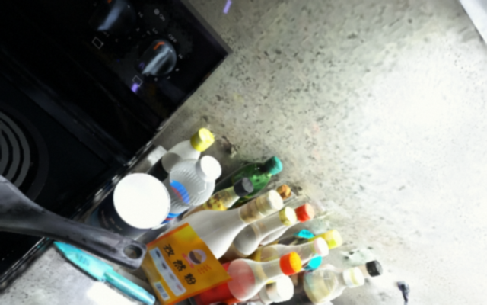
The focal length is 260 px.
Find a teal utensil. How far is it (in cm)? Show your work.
Position in the image: (136, 293)
Edge pixels: (56, 246), (155, 300)
Size in the image = √((155 − 56)² + (300 − 246)²) = 113 px
True size ≈ 17.9 cm
Distance = focal length × true size ÷ size in the image = 260 × 17.9 ÷ 113 = 41.2 cm
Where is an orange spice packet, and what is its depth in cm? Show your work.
Position in the image: (163, 264)
Edge pixels: (165, 233), (198, 294)
Size in the image = √((198 − 165)² + (294 − 233)²) = 69 px
True size ≈ 11.4 cm
Distance = focal length × true size ÷ size in the image = 260 × 11.4 ÷ 69 = 43.0 cm
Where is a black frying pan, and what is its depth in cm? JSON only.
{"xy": [35, 216], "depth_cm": 30.0}
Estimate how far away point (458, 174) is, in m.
0.46
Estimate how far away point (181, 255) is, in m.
0.41
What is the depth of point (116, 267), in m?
0.44
